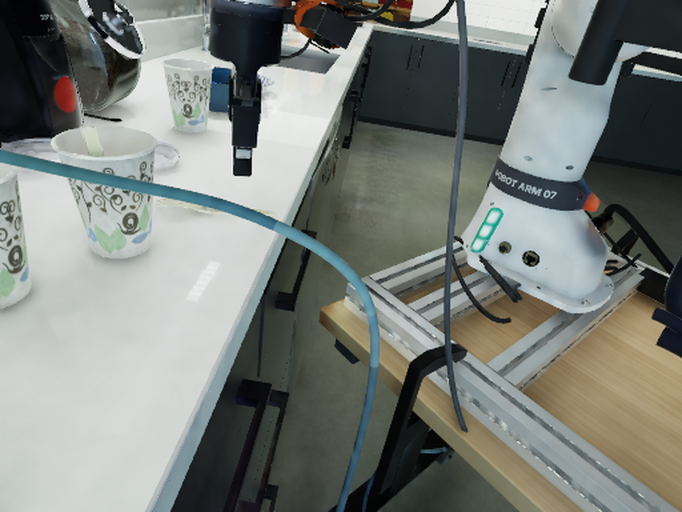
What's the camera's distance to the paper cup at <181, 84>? approximately 0.743 metres
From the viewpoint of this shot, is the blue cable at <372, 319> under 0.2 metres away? no
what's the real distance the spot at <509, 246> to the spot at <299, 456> approximately 0.941 metres
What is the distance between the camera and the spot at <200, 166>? approximately 0.676 metres
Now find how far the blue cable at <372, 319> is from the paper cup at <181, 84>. approximately 0.601 metres
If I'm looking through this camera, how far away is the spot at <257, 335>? approximately 0.525 metres
